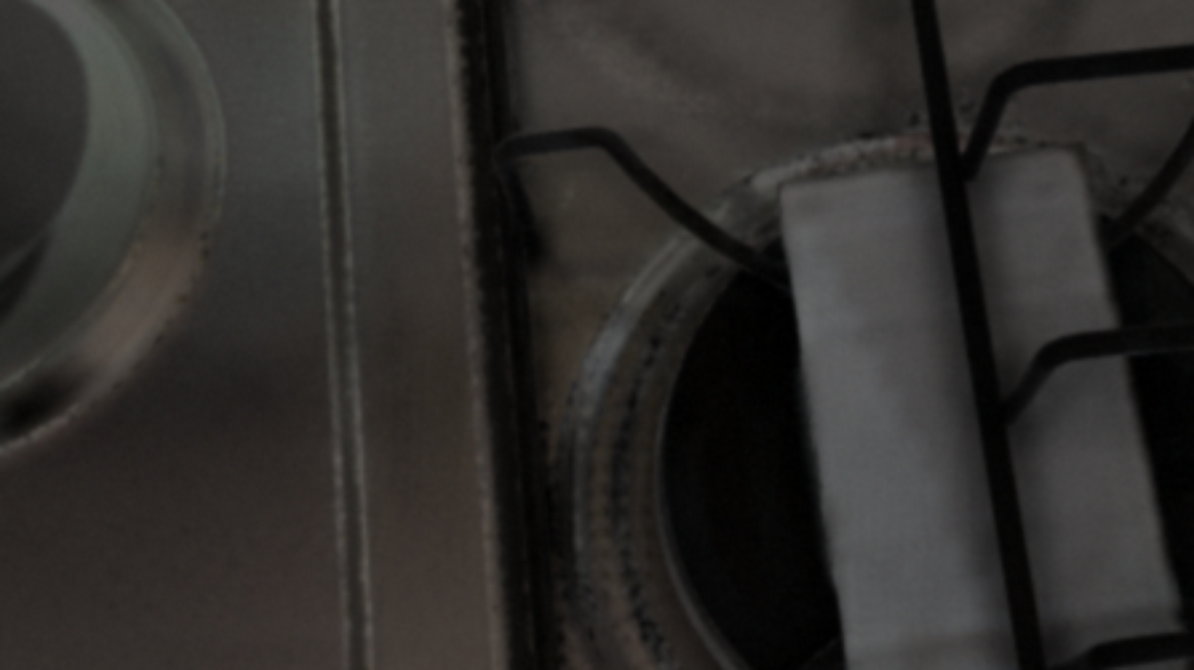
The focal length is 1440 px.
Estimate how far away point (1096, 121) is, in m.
0.343
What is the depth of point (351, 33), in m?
0.346
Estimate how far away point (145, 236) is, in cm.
33.3
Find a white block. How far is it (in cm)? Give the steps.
Location: (933, 489)
Edges: (815, 459), (980, 435)
Span in pixels = √((980 - 815)² + (459 - 435)²) = 167 px
Physical span ≈ 3.2 cm
Distance = focal length · physical span / span in pixels = 1440 · 3.2 / 167 = 27.6 cm
